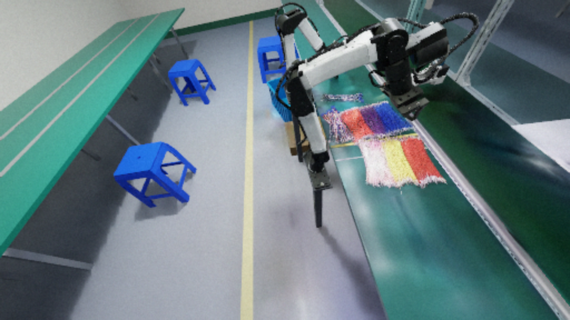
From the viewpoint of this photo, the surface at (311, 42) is 1.03 metres away.
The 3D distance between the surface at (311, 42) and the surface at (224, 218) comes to 1.39 metres.
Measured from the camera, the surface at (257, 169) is 1.83 metres away.
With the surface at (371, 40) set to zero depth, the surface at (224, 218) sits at 1.17 metres.
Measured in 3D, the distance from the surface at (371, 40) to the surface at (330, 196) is 1.29 metres.
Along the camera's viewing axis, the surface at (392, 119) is 0.98 metres out.
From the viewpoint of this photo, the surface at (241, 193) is 1.70 metres away.
